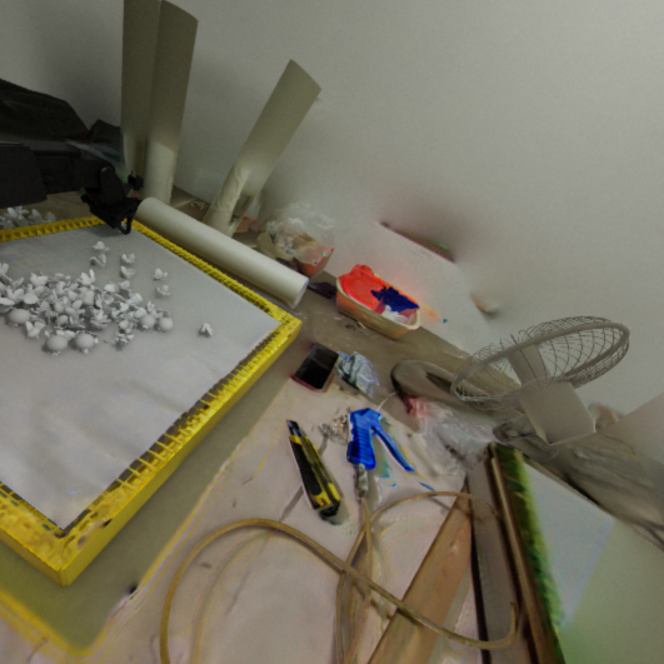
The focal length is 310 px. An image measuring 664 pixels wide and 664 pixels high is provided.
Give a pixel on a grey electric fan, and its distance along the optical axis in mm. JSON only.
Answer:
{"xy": [544, 423], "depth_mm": 633}

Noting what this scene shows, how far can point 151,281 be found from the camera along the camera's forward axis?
70.3 cm

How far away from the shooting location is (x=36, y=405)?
0.416m

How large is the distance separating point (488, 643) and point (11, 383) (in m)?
0.754

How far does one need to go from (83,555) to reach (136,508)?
0.078 meters

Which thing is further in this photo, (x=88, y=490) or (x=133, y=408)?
(x=133, y=408)

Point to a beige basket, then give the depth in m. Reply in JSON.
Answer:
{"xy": [388, 329], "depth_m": 0.994}

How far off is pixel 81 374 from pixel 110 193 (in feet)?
1.429

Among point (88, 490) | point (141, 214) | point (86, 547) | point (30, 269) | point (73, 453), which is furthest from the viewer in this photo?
point (141, 214)

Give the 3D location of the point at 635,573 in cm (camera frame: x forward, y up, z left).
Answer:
(59.4, -43.4, -54.7)

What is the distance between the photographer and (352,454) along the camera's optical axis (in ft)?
1.991

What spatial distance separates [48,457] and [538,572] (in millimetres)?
709

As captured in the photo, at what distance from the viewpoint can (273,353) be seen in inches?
26.75

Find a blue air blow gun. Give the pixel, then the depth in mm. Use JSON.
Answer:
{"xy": [355, 448], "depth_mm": 621}

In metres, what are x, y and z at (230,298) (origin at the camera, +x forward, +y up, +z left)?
(0.771, 0.087, 0.256)

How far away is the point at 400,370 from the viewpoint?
0.874 meters

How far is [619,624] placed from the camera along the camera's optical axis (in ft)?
1.622

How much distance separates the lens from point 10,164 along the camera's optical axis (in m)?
0.432

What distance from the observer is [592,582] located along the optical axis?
1.737 feet

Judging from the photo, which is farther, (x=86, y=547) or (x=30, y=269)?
(x=30, y=269)

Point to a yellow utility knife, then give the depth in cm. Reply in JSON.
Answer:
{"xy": [310, 450], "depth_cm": 58.4}
